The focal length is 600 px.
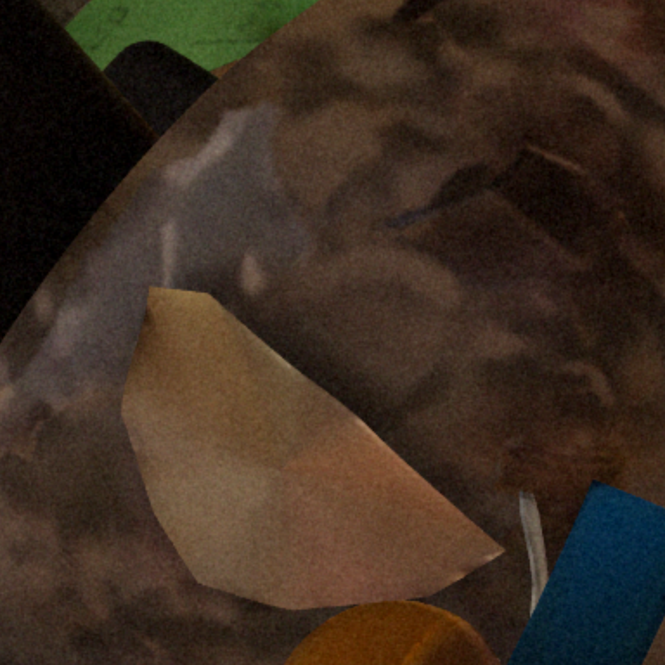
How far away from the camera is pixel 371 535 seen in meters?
0.15

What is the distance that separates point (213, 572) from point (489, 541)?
3.02 inches

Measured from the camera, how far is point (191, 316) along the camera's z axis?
0.16m

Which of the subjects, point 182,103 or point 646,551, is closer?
point 646,551

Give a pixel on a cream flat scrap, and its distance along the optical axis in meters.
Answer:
[229,508], 0.157 meters

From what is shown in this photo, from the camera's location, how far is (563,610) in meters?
0.08

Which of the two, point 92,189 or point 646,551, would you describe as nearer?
point 646,551

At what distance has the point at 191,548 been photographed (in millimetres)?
156

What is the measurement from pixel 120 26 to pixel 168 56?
416mm

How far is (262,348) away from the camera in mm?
155

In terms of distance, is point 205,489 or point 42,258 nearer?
point 205,489

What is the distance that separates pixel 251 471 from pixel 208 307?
4.5cm

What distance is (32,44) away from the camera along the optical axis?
0.20 metres

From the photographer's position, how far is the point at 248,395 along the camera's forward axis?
0.16 metres

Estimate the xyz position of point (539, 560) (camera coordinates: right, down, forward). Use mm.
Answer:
(52, 56, 134)

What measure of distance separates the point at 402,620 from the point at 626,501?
0.261ft

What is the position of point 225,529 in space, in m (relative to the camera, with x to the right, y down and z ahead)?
(-0.030, 0.053, 0.156)

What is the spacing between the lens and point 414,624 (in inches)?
5.36
